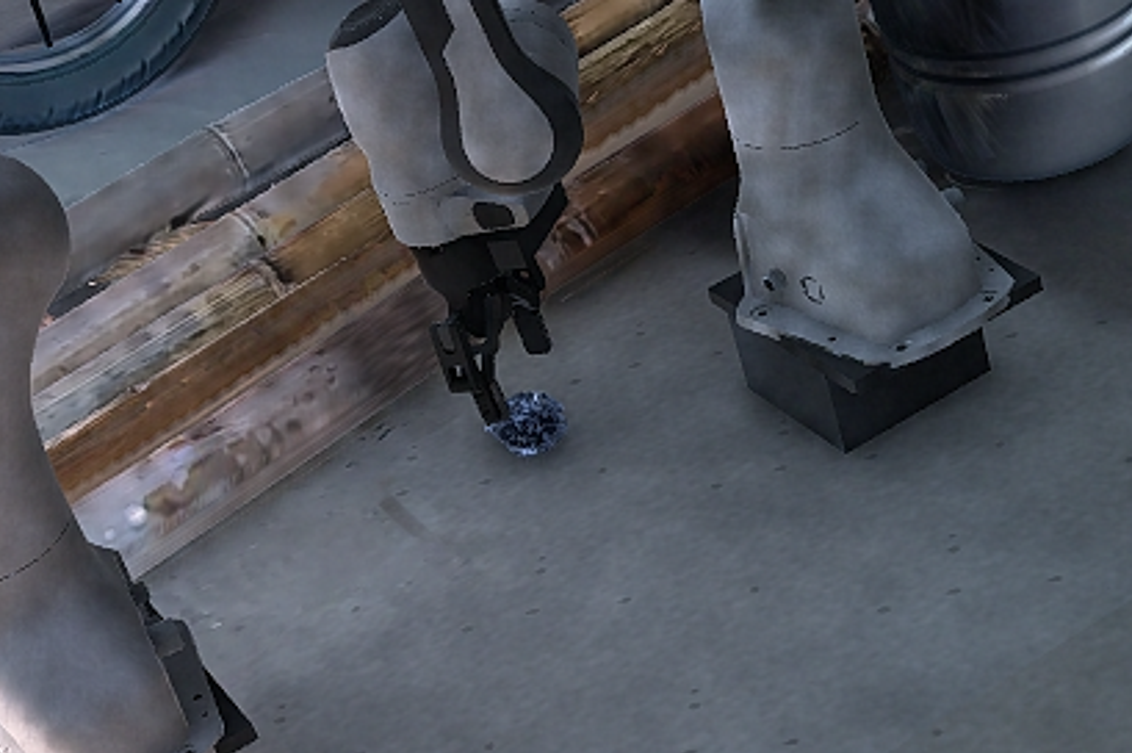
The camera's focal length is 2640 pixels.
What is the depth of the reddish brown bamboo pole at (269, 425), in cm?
215.2
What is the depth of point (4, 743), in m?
1.722
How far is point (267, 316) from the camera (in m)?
2.253
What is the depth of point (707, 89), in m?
2.459
